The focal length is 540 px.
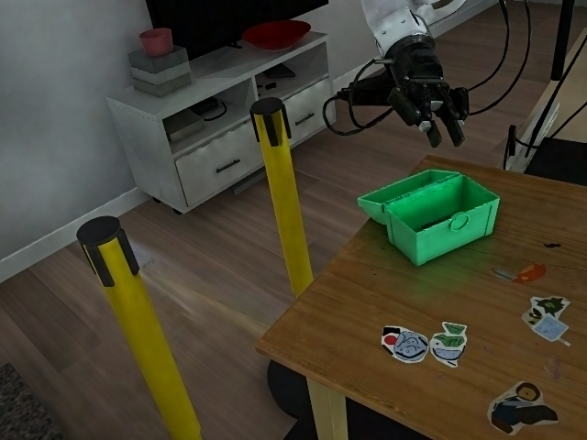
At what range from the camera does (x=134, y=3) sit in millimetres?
2358

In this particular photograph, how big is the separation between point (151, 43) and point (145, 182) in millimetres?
662

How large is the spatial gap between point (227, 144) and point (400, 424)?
5.403 ft

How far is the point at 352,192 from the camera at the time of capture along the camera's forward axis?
2571 mm

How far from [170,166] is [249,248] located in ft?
1.599

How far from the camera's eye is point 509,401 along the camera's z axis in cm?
55.0

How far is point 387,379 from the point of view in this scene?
0.591 meters

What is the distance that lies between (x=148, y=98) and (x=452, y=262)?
1.879 m

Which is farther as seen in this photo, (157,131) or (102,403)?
(157,131)

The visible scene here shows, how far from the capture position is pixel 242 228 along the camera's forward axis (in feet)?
8.022

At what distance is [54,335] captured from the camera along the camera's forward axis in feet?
6.675

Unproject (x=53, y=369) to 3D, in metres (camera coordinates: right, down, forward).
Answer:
(-0.845, 0.528, 1.898)

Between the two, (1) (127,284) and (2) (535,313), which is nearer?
(2) (535,313)

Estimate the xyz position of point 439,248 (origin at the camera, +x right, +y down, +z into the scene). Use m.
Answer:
(0.199, 0.039, 0.732)

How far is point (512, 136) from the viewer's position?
1.197 metres

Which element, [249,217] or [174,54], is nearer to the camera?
[174,54]

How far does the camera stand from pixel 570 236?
73.8 centimetres
